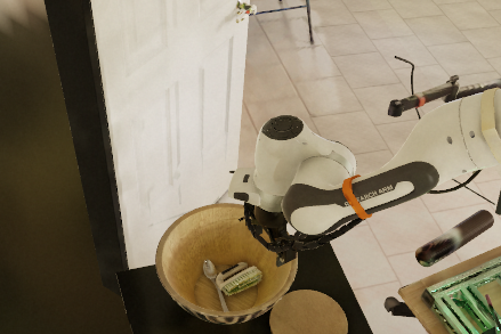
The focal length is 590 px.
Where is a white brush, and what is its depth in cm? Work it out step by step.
Position in the image: (249, 275)
Edge pixels: (219, 288), (257, 268)
Size in pixels = √((257 − 219)² + (288 − 268)²) = 43 px
Real size ≈ 10.3 cm
Depth = focal length × real size ÷ size in pixels = 590 × 10.3 ÷ 43 = 141.3 cm
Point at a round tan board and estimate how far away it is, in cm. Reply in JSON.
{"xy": [302, 324], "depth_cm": 136.9}
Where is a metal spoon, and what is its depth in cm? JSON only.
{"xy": [208, 265], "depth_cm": 143.5}
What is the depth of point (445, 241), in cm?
158.5
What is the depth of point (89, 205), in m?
1.907
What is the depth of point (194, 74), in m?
1.917
